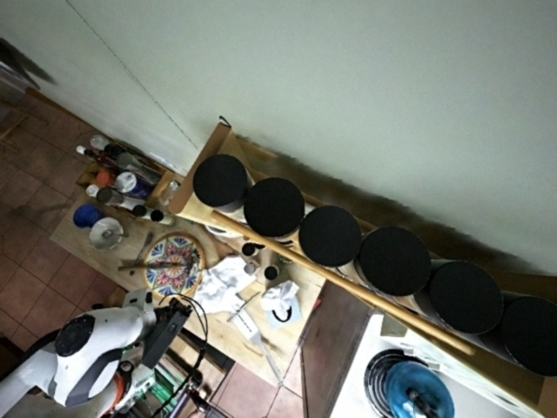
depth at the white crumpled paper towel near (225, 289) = 32.3 inches
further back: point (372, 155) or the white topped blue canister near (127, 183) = The white topped blue canister near (127, 183)
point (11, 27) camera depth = 9.6 inches
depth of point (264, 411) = 60.2 inches
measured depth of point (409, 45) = 2.7 inches
